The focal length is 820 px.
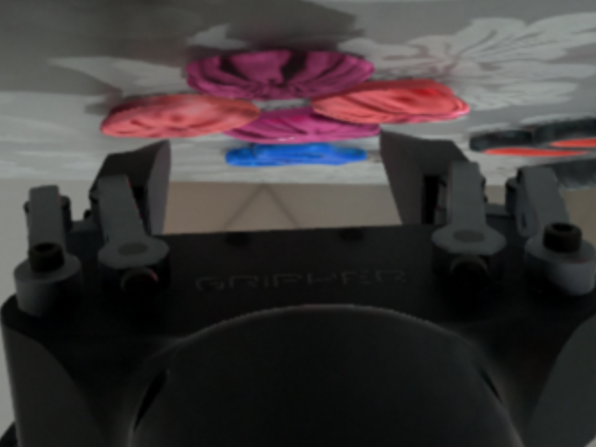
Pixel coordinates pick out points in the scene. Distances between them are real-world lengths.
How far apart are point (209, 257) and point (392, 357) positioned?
55 mm

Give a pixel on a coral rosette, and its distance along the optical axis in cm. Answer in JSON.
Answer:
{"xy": [374, 102], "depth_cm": 24.6}

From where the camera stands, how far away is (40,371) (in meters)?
0.12

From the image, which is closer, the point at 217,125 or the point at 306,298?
the point at 306,298

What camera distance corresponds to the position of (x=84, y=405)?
113 mm

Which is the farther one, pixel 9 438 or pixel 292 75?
pixel 9 438

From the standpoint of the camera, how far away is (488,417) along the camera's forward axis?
0.292 feet

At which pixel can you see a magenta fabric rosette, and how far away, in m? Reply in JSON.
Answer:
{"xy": [317, 70], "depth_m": 0.204}

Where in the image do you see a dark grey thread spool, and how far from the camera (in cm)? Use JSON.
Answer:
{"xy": [566, 177], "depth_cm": 50.5}

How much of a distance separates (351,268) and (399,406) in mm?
54

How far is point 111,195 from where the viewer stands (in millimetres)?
148

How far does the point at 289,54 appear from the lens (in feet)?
0.65

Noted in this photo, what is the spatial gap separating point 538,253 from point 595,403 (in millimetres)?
25

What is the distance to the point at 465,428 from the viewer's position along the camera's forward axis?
0.08m

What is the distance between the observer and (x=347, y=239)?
0.474 feet

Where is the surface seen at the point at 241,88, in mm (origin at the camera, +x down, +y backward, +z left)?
(-36, -216, 15)

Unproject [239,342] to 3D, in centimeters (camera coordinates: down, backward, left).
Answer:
(1.3, -9.4, 0.7)

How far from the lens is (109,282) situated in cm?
12.4

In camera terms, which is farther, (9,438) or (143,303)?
(9,438)
